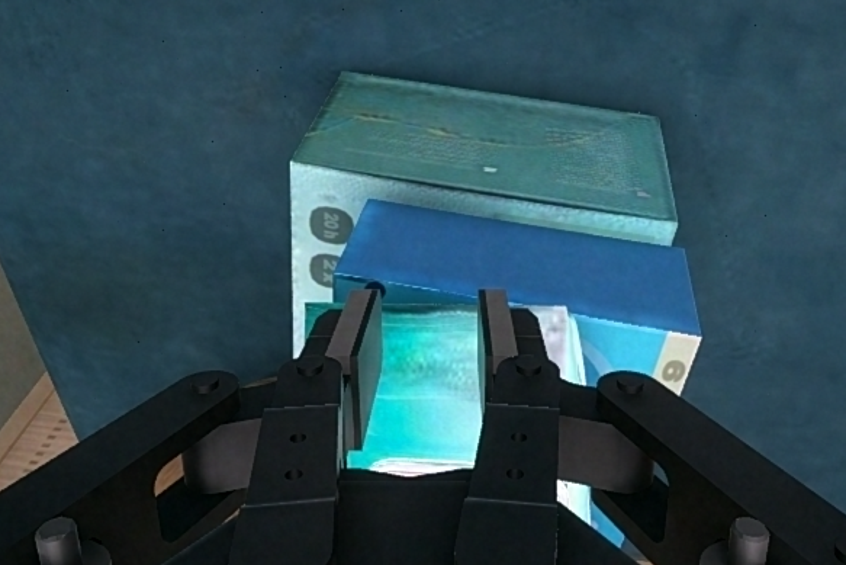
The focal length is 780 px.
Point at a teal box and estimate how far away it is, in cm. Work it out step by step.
Location: (453, 148)
Edges: (291, 223), (650, 115)
Size in pixels = √((650 - 291)² + (223 - 115)²) = 375 px
Real size ≈ 18.2 cm
Distance from the camera = focal length × real size / size in pixels = 780 × 18.2 / 375 = 37.9 cm
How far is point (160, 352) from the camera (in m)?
0.53
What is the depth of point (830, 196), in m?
0.41
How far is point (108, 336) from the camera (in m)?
0.53
